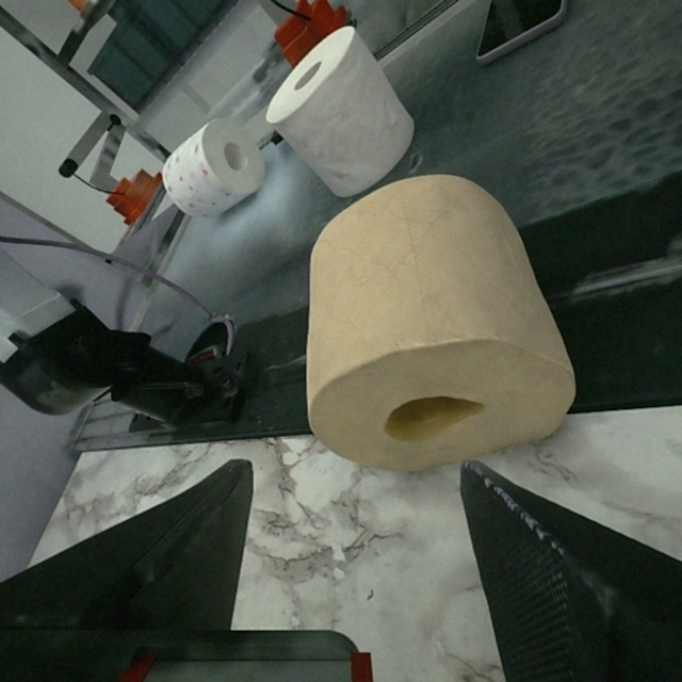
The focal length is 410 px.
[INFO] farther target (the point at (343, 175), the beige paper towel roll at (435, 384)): The point at (343, 175)
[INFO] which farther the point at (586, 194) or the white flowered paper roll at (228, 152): The white flowered paper roll at (228, 152)
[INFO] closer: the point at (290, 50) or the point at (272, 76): The point at (290, 50)
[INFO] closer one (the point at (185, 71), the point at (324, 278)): The point at (324, 278)
